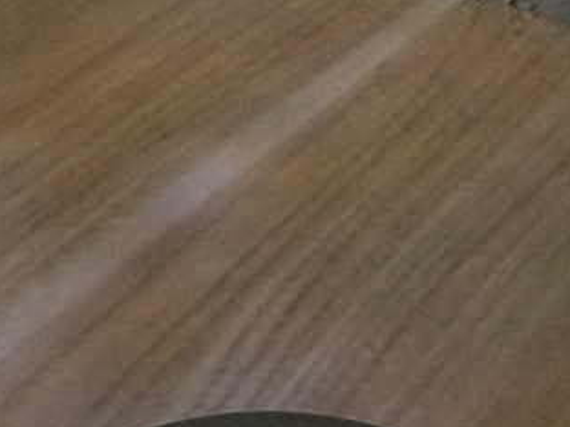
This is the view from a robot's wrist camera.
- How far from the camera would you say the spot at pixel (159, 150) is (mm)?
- Looks like 380mm.
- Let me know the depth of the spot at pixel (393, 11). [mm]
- Roughly 440mm.
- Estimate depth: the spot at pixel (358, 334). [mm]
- Around 322mm.
